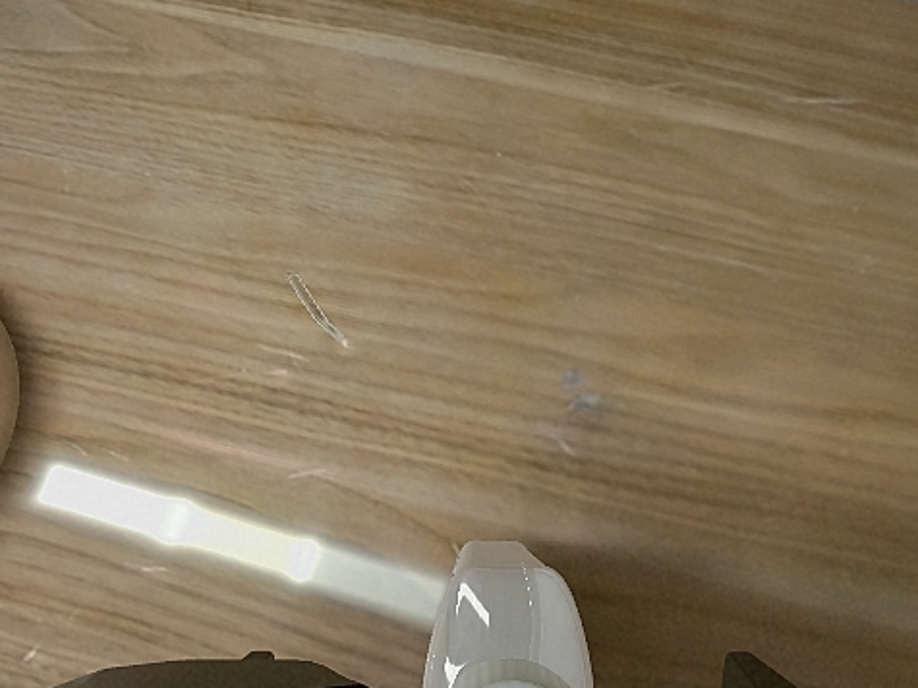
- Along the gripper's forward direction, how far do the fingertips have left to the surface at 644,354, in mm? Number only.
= 119
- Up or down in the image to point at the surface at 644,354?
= up
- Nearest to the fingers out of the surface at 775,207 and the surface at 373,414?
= surface at 373,414
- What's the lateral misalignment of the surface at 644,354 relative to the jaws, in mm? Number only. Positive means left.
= -59
